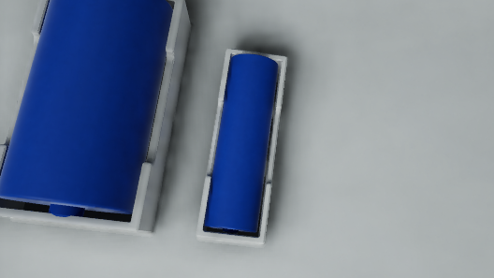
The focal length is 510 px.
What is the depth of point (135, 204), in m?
0.129
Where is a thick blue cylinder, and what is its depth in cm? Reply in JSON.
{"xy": [107, 74], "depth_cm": 12.6}
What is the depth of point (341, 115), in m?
0.162
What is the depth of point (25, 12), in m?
0.162
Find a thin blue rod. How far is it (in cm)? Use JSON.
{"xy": [246, 92], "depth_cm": 14.6}
